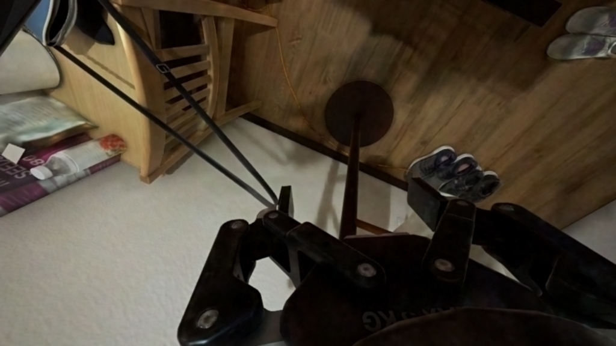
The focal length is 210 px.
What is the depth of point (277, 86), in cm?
125.2
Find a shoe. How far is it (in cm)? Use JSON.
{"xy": [568, 42], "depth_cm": 85.2}
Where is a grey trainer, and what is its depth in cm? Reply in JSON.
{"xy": [442, 161], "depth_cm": 123.3}
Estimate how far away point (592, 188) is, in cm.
115.4
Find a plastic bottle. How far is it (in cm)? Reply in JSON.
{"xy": [106, 149], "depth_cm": 63.9}
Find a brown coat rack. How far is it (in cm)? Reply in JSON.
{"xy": [367, 122], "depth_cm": 122.1}
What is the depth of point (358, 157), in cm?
77.3
